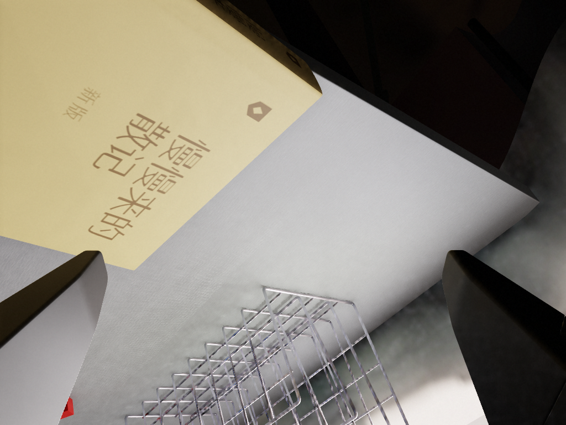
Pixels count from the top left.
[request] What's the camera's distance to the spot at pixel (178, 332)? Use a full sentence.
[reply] The estimated depth of the spot at pixel (178, 332) from the camera is 49cm.
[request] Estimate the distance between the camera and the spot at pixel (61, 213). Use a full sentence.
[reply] The camera depth at the spot at pixel (61, 213) is 29cm.
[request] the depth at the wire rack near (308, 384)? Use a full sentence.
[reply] The wire rack near (308, 384) appears at a camera distance of 49cm.
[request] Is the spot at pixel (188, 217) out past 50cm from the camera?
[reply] No
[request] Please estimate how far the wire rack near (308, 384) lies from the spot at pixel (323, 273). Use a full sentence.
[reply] Taking depth into account, the wire rack near (308, 384) and the spot at pixel (323, 273) are 10cm apart.
